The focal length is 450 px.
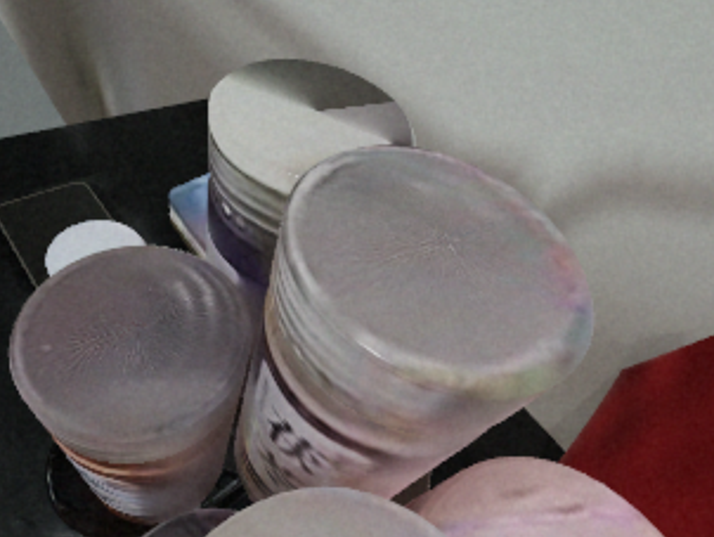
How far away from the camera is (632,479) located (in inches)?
9.32

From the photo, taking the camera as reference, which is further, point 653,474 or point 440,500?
point 653,474

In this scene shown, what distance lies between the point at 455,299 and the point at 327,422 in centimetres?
3.6

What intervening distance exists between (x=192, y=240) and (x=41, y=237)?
12.5 centimetres

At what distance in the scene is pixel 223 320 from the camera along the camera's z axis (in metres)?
0.119

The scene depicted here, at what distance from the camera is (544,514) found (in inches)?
5.96

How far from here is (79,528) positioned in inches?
6.68

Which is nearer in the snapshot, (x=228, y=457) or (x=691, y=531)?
(x=691, y=531)

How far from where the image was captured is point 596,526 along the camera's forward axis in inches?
6.06

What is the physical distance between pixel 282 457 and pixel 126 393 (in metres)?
0.044

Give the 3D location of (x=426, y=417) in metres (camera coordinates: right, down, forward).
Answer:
(0.009, 0.026, 0.078)

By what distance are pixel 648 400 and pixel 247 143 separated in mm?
255

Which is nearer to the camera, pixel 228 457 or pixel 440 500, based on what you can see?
pixel 440 500

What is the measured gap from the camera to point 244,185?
0.118 metres

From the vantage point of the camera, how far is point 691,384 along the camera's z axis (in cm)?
23.5

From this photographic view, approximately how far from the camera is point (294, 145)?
11.8 cm

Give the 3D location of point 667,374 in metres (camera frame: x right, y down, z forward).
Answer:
(0.153, 0.056, 0.256)
